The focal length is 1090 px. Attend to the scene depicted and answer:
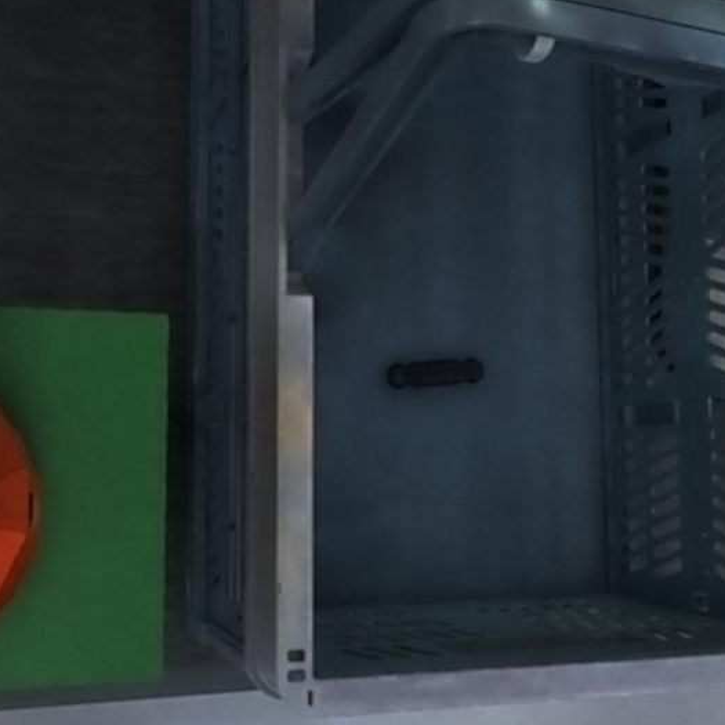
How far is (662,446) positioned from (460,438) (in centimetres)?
10.5

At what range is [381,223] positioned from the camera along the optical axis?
0.468 metres

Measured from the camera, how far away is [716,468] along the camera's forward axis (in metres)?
0.420

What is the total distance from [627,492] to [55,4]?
316 millimetres

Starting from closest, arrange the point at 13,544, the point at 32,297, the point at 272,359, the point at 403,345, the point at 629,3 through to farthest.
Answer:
the point at 629,3
the point at 13,544
the point at 272,359
the point at 32,297
the point at 403,345

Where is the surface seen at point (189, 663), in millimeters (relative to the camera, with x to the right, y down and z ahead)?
(-68, 119, 427)

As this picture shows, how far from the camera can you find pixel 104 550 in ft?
0.833

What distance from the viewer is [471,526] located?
1.535 feet

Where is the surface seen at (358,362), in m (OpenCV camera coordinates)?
(-0.002, 0.000, 0.458)

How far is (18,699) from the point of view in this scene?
405 mm

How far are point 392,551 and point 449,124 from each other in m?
0.189

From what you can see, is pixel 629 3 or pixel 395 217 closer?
pixel 629 3

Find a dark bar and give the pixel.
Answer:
[397,379]

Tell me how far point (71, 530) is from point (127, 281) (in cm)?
19.8

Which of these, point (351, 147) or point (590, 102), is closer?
point (351, 147)

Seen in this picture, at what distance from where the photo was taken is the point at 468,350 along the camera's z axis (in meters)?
0.476

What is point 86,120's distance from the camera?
435mm

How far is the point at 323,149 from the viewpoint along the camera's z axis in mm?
463
